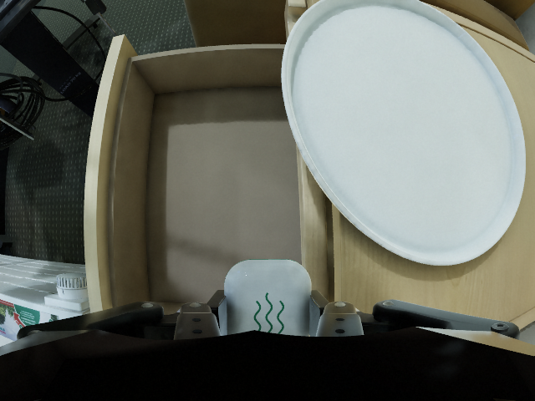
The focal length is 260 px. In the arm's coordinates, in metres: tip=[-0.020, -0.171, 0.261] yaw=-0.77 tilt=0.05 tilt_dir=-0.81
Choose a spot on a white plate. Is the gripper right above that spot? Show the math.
White plate: at (455, 160)
Spot straight below the gripper: (260, 263)
Offset right in the picture ≈ 0.158 m
Offset up in the picture ≈ 0.097 m
Picture right, in the arm's axes = (cos(yaw), sin(yaw)) = (cos(-0.77), sin(-0.77)) = (0.718, -0.696)
Picture up, in the arm's axes = (-sin(yaw), cos(yaw)) = (0.696, 0.718)
Move = offset right × picture right + offset up × picture up = 0.158 × (0.718, -0.696) + 0.097 × (0.696, 0.718) = (0.181, -0.040) m
Target = tip + move = (-0.020, -0.171) + (0.181, -0.040) = (0.161, -0.211) m
Distance to move = √(0.181² + (-0.040)²) = 0.185 m
Lined up (within 0.02 m)? 0.185 ≥ 0.02, so no
